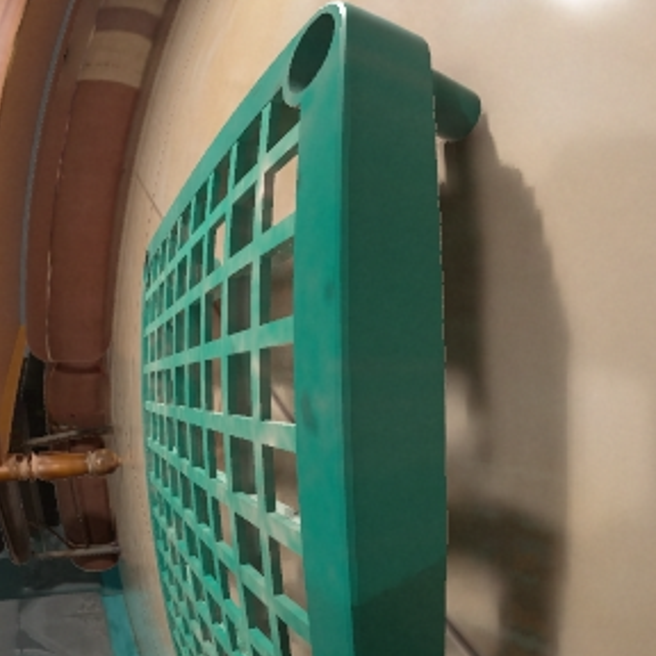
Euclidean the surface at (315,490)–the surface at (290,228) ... 4.8 cm
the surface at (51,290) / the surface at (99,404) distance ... 30.7 cm
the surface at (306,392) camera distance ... 7.8 cm
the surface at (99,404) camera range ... 106.2 cm
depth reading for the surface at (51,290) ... 92.7 cm
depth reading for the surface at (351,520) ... 6.7 cm
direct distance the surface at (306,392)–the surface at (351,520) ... 2.3 cm
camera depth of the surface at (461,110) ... 10.1 cm
